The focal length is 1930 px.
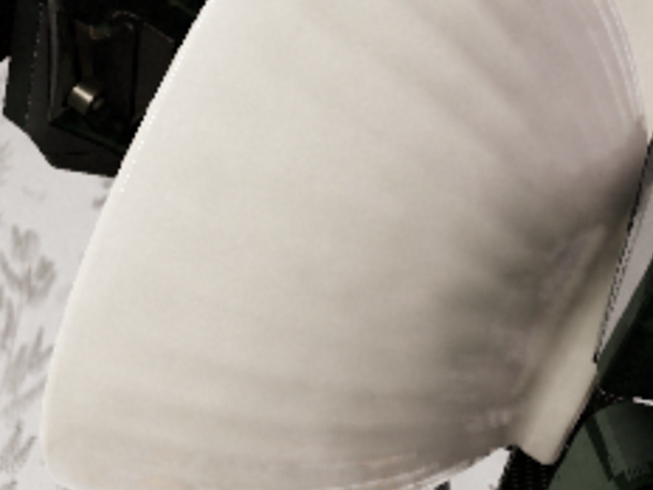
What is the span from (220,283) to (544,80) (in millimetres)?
50

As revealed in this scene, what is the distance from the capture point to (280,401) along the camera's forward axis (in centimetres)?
24.9

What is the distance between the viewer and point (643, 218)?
9.84 inches

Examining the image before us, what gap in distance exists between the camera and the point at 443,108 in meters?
0.24

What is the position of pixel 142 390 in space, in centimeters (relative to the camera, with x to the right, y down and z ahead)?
(-2.4, 1.9, 24.9)

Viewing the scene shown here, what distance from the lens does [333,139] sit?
0.779 ft

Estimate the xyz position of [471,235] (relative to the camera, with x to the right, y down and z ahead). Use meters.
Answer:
(0.018, -0.001, 0.246)

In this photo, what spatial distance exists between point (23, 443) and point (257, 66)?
0.40 m

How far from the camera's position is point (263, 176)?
237 millimetres

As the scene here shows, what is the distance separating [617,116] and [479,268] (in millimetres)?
34

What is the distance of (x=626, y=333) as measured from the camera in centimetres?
22.0

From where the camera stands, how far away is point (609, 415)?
0.22m

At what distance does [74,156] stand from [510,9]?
0.13 m

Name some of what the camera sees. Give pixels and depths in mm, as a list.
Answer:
- white container (415,170): 241 mm

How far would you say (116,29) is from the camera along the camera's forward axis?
32.5cm
